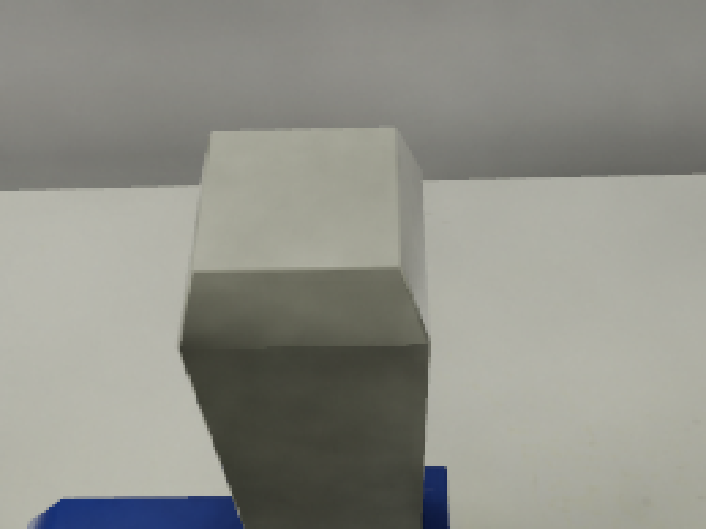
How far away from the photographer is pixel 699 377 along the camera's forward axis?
42.1cm

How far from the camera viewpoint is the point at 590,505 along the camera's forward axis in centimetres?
37.6

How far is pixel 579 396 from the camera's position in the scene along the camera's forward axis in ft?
1.36

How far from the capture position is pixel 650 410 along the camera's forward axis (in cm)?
40.9

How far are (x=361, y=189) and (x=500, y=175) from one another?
0.51m

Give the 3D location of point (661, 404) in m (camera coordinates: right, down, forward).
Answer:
(0.154, 0.070, 0.411)

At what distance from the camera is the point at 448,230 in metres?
0.49

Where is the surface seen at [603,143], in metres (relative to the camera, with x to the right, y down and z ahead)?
(0.156, -0.072, 0.536)

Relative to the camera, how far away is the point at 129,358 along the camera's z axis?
0.44 meters

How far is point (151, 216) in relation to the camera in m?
0.51

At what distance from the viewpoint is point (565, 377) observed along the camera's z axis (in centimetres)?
42.4

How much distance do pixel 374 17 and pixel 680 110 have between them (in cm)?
19.1
